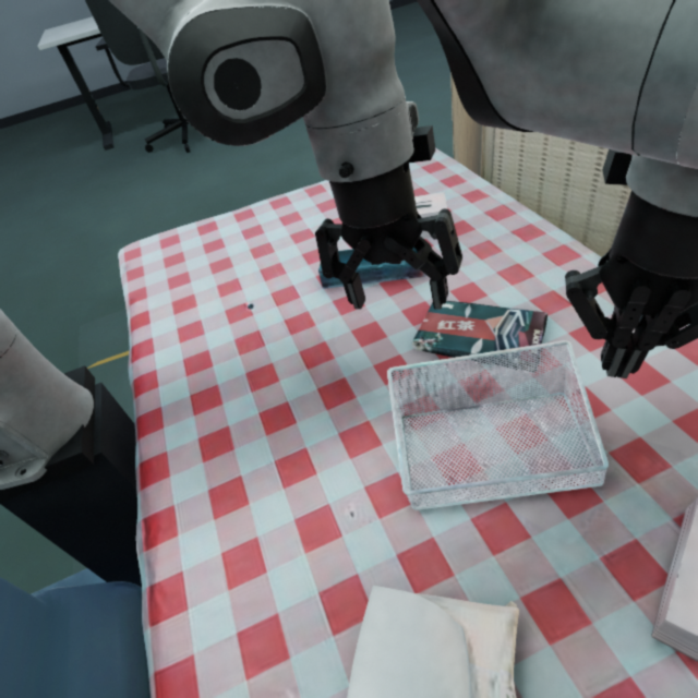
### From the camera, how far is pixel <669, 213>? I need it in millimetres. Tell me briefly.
310 mm.

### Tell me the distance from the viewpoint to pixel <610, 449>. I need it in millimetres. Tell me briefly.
Somewhere near 512 mm.

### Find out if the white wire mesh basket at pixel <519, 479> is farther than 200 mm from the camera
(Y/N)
Y

